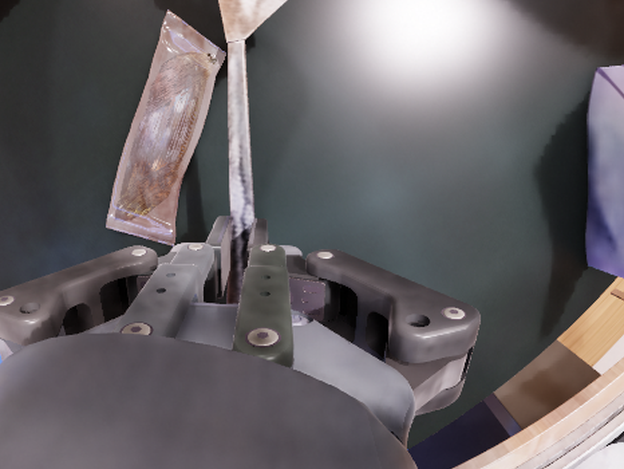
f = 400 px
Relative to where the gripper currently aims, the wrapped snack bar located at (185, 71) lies 35mm left and 77mm up.
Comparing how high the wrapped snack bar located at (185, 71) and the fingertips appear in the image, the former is higher.
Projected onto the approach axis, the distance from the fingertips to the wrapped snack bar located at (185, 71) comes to 48mm.
